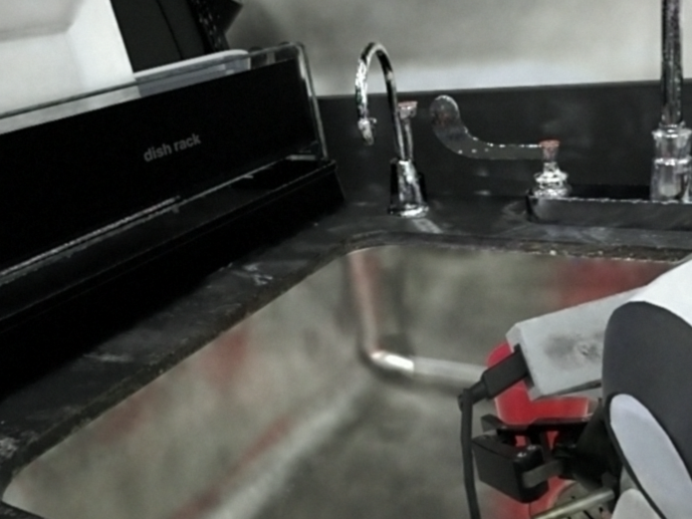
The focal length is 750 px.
Q1. Of the point at [628, 459] and the faucet handle at [470, 145], is the latter farther from the camera?
A1. yep

Q2. Which is nearer to the camera, would you say: the point at [307, 511] or the point at [444, 214]?
A2. the point at [307, 511]

Q3. What's the camera depth reading for the dish rack at [142, 177]? I need it in meters.
A3. 0.574 m

Q4. From where this photo was taken, how far away is the point at [182, 29]? I need it in meters.
A4. 0.691 m

Q5. Could you tell me how far apart the dish rack at [142, 177] and the faucet handle at [470, 145] really are? I need it in meters.
A5. 0.276 m

Q6. Please compare the point at [395, 265] and the point at [84, 138] and say which is nearer to the camera.
A6. the point at [84, 138]

Q7. What depth does the camera see the point at [172, 354] at? I need it in meters.
A7. 0.523 m

Q8. Let me check the distance from the point at [444, 214] to the point at [172, 354]. I need it in meters.
A8. 0.300 m

